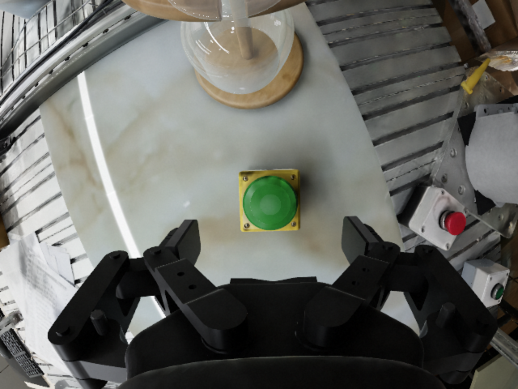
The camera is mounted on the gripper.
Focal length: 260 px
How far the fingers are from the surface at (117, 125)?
Around 327 millimeters to the surface at (117, 125).
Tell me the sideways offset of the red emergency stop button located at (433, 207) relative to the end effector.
Should be 219 millimeters to the right.
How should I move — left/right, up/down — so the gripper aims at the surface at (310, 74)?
I'd say 60 millimeters to the right and 132 millimeters up.
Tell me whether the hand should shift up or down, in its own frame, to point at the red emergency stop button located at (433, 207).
In gripper coordinates, pointing straight at the red emergency stop button located at (433, 207) requires the gripper to move down.
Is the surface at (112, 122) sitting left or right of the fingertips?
Confirmed: left.
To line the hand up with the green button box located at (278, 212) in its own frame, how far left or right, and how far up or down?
To center the green button box located at (278, 212) on the tool axis, the gripper moves 10 millimeters to the right and 31 millimeters down.
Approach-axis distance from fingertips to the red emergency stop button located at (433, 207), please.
Estimated 134 millimeters.
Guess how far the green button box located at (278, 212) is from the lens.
It's about 272 millimeters away.
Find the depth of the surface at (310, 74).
Somewhere near 337 millimeters.
